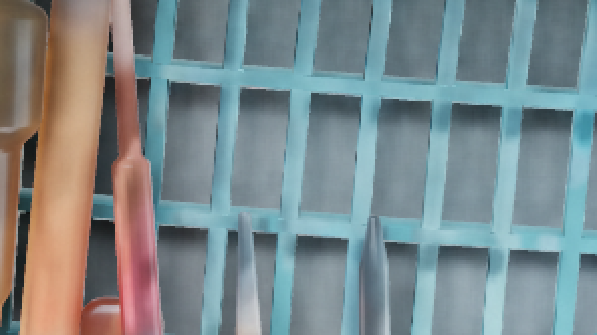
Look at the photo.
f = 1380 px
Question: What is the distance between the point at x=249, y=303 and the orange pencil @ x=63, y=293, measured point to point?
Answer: 23 mm

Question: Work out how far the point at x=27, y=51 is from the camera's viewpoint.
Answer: 163 mm

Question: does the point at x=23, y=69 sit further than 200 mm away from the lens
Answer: No

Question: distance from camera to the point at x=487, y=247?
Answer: 177 mm

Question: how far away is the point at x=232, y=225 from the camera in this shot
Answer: 178 mm

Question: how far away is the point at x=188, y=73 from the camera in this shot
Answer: 175 mm

